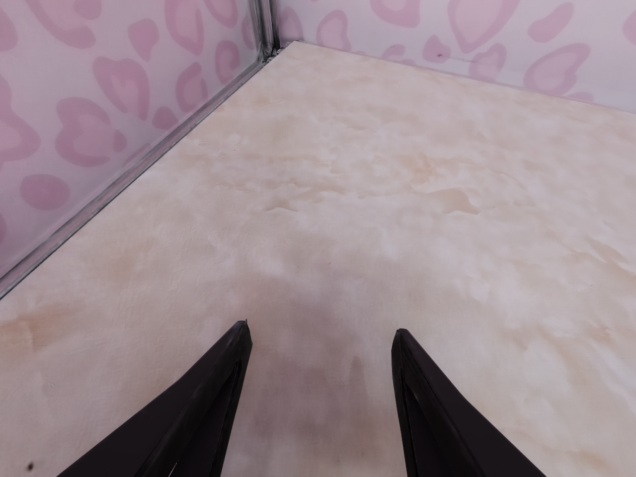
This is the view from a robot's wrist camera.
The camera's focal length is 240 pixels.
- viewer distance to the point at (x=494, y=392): 13.8 cm
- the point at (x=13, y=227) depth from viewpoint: 21.6 cm
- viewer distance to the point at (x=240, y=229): 19.1 cm
